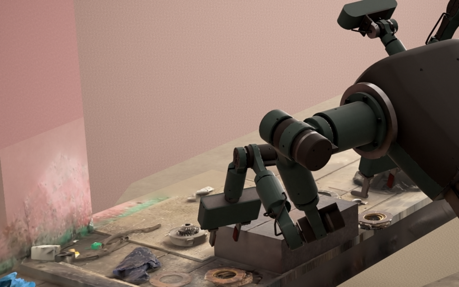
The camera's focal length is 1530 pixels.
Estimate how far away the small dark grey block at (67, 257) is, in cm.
408.0
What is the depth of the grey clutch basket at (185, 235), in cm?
409.3
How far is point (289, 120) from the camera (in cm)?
316.6
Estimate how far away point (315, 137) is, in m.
3.110
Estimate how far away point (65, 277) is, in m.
3.868
